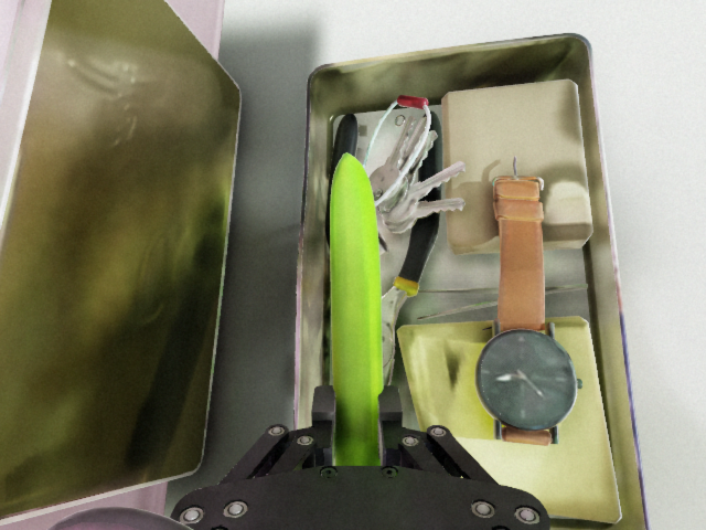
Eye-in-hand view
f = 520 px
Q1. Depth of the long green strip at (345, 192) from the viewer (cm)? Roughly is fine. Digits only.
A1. 20

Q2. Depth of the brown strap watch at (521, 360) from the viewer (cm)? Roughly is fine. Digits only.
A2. 22

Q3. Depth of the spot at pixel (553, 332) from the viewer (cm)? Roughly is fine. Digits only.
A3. 23

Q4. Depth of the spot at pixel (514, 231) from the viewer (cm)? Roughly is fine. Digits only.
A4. 24

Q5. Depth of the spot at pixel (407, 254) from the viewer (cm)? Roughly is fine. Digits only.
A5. 27

